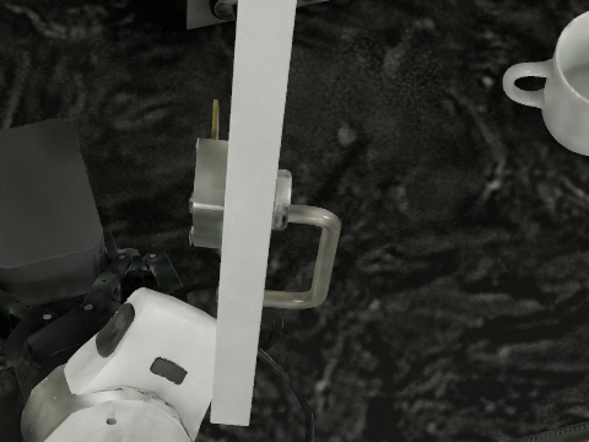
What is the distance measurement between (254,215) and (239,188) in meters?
0.026

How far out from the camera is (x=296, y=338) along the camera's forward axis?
5.638 ft

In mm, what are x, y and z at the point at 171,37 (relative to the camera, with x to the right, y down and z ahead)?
(-89, -133, 1804)

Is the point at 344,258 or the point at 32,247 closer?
the point at 32,247

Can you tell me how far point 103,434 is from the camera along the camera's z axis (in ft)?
4.309

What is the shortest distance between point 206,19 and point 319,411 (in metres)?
0.297

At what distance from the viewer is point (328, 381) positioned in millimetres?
1708

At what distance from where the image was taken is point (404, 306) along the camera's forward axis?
1.731 meters

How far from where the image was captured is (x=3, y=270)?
1.486m

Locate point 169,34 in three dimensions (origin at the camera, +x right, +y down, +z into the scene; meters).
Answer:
(-0.090, -0.135, 1.805)

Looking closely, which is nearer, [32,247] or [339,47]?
[32,247]

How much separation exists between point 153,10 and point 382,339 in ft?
0.946

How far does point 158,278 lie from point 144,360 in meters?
0.139

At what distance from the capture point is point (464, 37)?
1815 millimetres

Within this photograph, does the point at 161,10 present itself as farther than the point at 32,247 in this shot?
Yes

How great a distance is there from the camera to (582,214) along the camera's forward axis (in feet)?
5.790

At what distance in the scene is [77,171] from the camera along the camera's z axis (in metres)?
1.511
